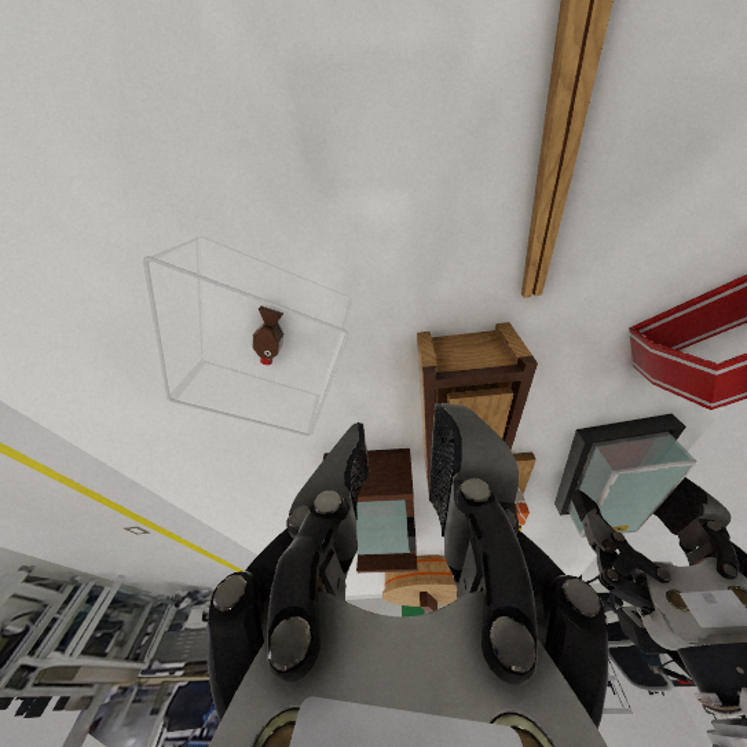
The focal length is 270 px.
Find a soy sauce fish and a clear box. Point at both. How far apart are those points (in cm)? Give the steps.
Soy sauce fish: at (266, 344), depth: about 17.4 cm
Clear box: at (201, 319), depth: about 17.6 cm
Offset in the image plane: about 4.6 cm
Depth offset = 17.6 - 17.4 = 0.2 cm
Straight-line distance = sqrt(offset in the image plane^2 + depth offset^2) = sqrt(4.6^2 + 0.2^2) = 4.6 cm
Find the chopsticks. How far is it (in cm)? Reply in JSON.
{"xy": [561, 138], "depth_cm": 11.4}
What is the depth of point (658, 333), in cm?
18.4
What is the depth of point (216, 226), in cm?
14.3
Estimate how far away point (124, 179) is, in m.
0.130
